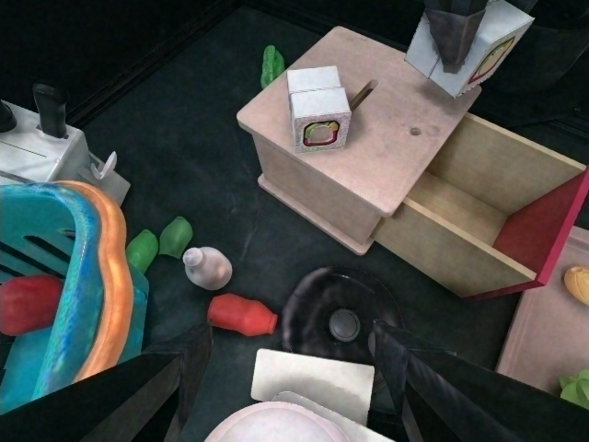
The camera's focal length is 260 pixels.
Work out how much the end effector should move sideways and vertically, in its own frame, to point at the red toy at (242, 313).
left 4.4 cm, down 7.2 cm
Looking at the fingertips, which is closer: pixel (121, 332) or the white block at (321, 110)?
pixel (121, 332)
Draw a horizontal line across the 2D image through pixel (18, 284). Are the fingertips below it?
yep
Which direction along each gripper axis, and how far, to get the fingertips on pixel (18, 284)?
left 24.0 cm, down 4.5 cm, forward 11.6 cm
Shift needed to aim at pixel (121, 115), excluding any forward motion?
left 24.4 cm, up 11.2 cm
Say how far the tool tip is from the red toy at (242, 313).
13.9 cm
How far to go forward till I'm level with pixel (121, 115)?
31.2 cm
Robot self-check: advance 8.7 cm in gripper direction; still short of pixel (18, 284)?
yep
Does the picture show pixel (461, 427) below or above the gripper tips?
below
